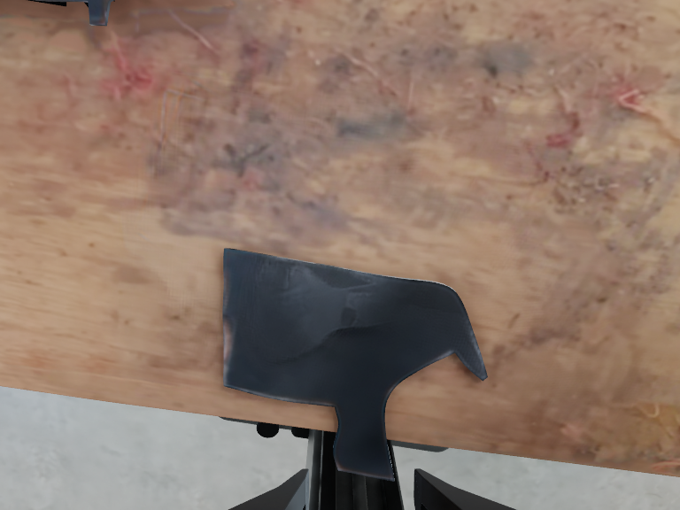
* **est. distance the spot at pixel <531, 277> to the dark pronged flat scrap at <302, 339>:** 0.10 meters
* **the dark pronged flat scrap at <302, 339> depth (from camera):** 0.17 meters
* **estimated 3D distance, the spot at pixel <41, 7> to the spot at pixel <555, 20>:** 0.18 meters
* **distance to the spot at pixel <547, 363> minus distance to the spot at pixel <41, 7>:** 0.04 meters
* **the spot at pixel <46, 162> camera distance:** 0.16 meters
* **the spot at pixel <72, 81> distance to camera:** 0.15 meters
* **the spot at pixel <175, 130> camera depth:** 0.15 meters
